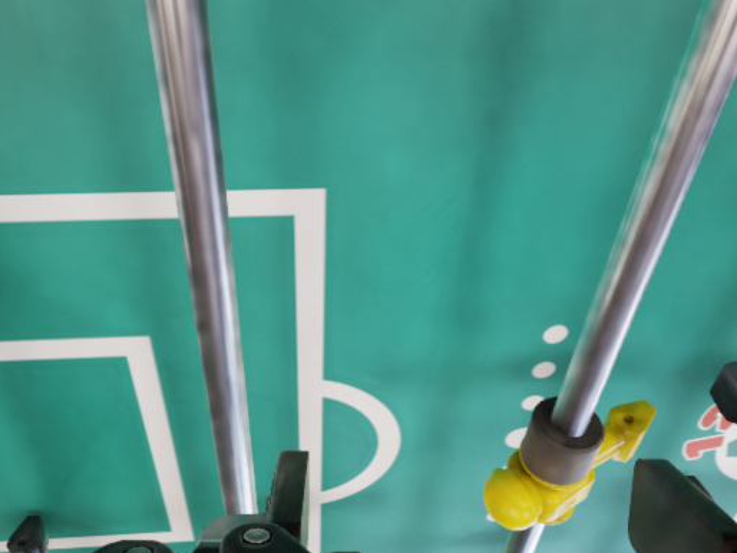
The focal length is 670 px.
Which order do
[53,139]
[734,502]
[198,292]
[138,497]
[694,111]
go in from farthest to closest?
1. [734,502]
2. [138,497]
3. [53,139]
4. [198,292]
5. [694,111]

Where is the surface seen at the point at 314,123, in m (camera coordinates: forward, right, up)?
(0.281, -0.022, 0.063)

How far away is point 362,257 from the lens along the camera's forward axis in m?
0.328

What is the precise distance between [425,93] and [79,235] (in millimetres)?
166

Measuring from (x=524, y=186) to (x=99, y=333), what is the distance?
0.222 m

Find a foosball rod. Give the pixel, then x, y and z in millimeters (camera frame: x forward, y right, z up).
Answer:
(693,99), at (201, 94, 51)

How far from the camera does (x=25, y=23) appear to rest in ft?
0.795

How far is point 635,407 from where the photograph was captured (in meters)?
0.354

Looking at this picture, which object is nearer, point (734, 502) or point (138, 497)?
point (138, 497)

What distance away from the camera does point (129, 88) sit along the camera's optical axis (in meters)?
0.262

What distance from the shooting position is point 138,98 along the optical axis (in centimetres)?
26.5

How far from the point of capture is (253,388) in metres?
0.379

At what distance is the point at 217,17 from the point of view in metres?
0.250

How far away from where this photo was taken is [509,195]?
31.6 cm

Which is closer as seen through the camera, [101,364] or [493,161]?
[493,161]

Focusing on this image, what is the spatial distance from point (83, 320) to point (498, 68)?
23.0 centimetres

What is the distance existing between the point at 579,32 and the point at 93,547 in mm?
447

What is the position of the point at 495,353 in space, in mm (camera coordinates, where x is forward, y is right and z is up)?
(383, 71, -43)
